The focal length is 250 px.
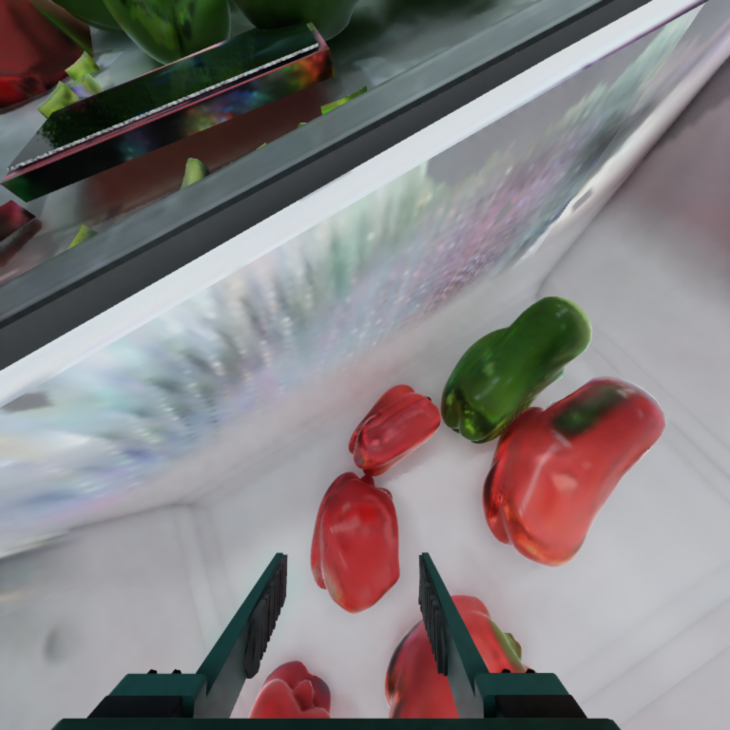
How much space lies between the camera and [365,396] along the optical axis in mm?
283

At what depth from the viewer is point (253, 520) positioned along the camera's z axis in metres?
0.267

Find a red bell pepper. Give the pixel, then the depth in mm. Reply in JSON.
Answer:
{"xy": [354, 554], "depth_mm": 184}

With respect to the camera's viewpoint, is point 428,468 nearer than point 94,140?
No

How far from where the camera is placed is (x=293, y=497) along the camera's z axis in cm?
26.8

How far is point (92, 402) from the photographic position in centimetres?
9.7

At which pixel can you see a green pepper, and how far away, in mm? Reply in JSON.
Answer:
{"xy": [488, 386], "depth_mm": 212}

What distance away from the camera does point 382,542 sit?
0.632ft

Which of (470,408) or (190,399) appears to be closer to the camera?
(190,399)

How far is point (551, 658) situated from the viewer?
0.201 meters

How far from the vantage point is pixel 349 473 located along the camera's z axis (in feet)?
0.772

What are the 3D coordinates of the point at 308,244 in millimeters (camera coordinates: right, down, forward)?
(-20, -43, 90)

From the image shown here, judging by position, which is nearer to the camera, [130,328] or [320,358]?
[130,328]

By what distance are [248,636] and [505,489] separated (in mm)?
181

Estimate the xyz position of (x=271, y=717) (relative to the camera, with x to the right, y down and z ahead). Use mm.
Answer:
(-67, 251, 178)

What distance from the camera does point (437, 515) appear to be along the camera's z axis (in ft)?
0.798

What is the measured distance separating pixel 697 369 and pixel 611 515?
0.143 m

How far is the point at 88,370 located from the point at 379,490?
20.6 cm

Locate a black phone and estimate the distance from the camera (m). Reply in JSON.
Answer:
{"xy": [104, 128], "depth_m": 0.119}

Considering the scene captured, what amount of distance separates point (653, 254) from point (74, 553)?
0.483 meters
